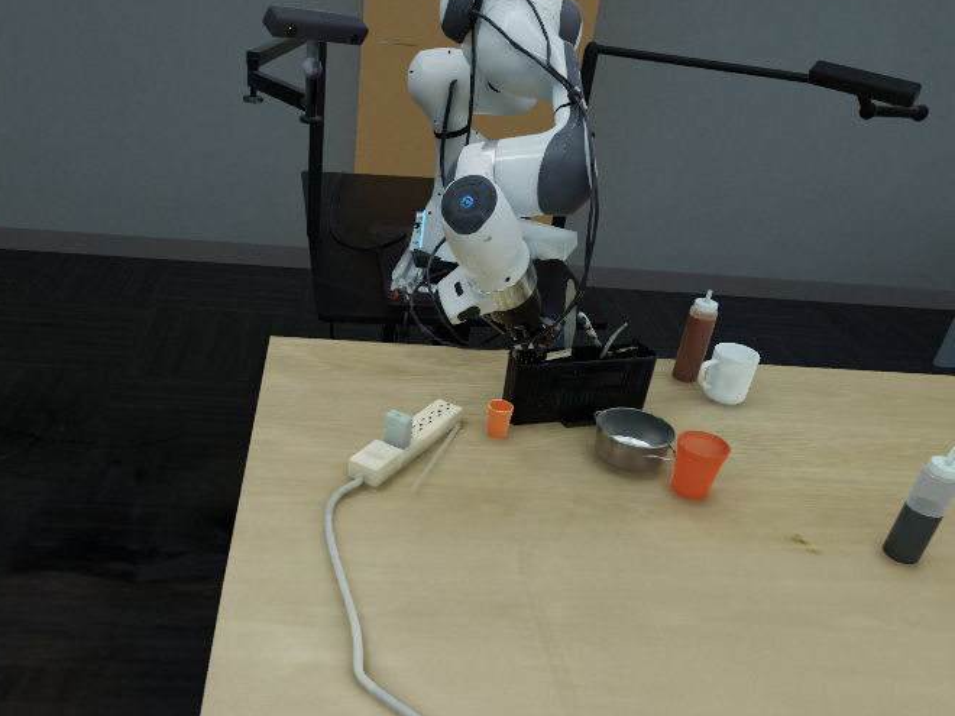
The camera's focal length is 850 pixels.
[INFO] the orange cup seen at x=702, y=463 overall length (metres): 0.1
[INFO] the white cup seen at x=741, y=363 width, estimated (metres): 0.1
